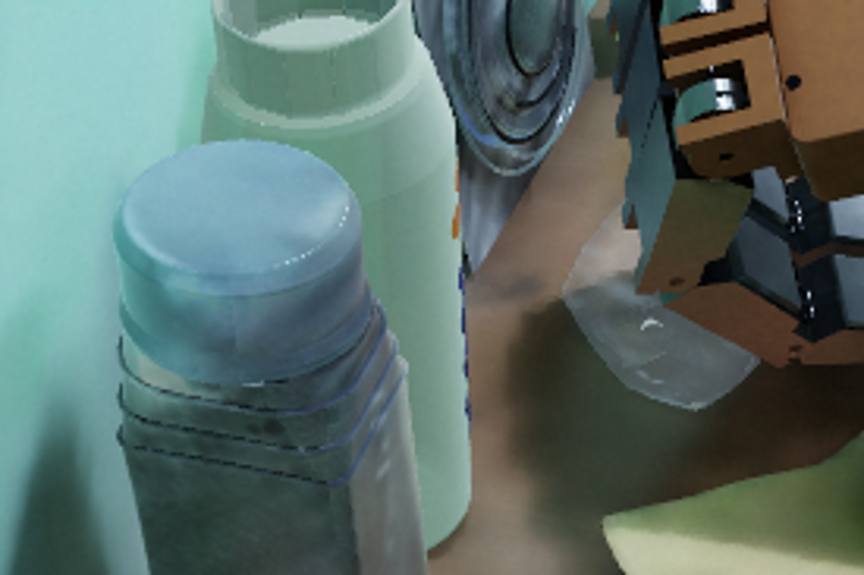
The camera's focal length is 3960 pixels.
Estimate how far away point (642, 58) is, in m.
1.247
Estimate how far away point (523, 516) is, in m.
1.267
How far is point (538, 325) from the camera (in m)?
1.347
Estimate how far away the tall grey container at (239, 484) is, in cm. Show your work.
Physical span ≈ 8.6 cm
Opposite edges: (132, 496), (417, 466)
Span in pixels = √((417 − 132)² + (496 − 466)²) = 287 px
Depth = focal length × physical span / span in pixels = 3960 × 8.6 / 287 = 118.7 cm
